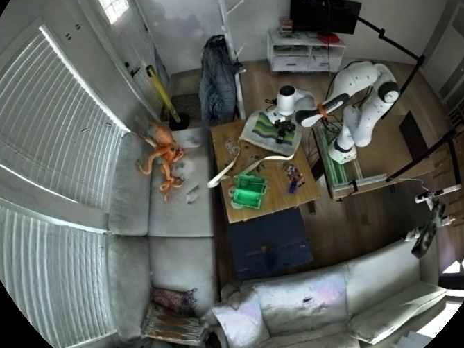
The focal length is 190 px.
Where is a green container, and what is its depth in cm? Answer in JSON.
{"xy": [245, 199], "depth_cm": 94.3}
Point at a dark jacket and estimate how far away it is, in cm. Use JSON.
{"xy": [213, 84], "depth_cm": 108.1}
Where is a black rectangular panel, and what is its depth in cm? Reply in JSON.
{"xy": [419, 142], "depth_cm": 98.6}
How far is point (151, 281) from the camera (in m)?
1.177
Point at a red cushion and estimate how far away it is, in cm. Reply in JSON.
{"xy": [173, 303], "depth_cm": 105.0}
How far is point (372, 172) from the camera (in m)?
1.135
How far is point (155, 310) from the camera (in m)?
1.021
